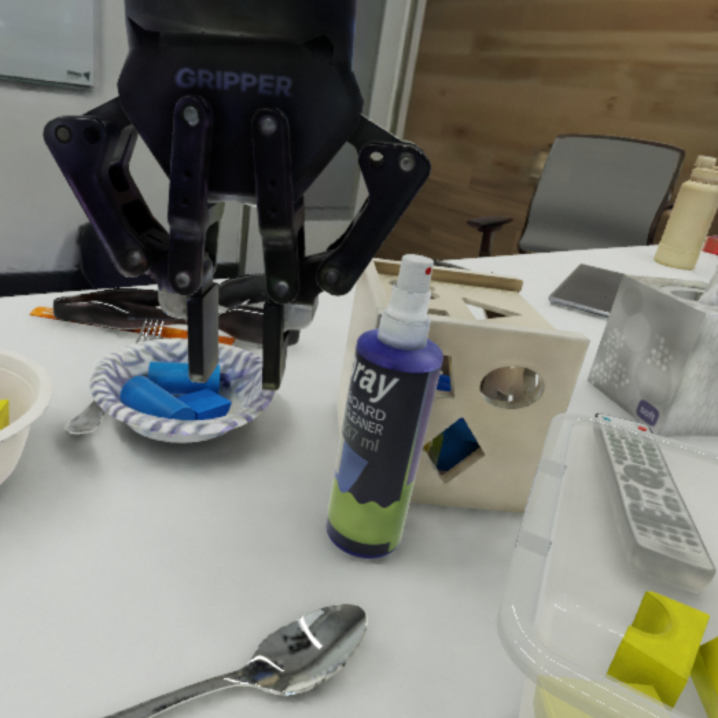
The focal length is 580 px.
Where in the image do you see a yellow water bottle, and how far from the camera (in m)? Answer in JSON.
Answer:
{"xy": [699, 202], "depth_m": 1.359}

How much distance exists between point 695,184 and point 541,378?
124.4 cm

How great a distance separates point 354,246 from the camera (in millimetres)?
201

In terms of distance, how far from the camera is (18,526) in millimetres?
341

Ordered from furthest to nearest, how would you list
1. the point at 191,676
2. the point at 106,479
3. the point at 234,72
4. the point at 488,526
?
1. the point at 488,526
2. the point at 106,479
3. the point at 191,676
4. the point at 234,72

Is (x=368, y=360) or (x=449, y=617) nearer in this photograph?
(x=368, y=360)

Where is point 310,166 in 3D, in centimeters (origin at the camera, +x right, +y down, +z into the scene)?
(-1.7, -6.6, 19.4)

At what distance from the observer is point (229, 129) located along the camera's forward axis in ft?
0.62

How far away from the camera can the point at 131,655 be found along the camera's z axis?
0.28 meters

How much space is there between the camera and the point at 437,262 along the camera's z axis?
1.01 meters

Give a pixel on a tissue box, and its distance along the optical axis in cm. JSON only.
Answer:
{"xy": [702, 385], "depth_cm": 57.3}

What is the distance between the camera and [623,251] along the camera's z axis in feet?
5.02

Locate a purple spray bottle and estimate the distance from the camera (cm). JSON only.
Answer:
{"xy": [363, 481], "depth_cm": 34.2}

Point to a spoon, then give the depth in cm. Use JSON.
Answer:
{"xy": [308, 645], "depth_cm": 29.9}

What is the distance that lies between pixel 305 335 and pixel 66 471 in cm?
33.5

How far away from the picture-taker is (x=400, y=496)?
0.35 metres

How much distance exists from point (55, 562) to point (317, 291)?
0.24m

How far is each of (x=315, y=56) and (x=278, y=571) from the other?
0.28 m

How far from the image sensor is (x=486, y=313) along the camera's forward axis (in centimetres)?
50.8

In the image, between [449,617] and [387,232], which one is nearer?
[387,232]

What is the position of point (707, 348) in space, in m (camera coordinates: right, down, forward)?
(0.324, -0.011, 0.554)
